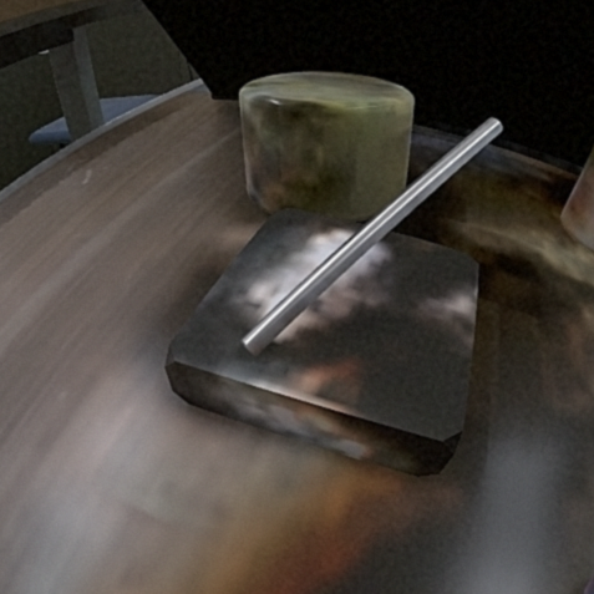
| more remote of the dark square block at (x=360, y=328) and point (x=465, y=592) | The dark square block at (x=360, y=328). |
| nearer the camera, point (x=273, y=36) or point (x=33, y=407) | Point (x=33, y=407). |
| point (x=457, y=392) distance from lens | 9 cm. |
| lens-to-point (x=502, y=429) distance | 10 cm. |
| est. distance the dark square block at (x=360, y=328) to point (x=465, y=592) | 7 cm. |
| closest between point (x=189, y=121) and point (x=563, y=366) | Point (x=563, y=366). |
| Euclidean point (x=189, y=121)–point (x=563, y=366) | 28 cm. |
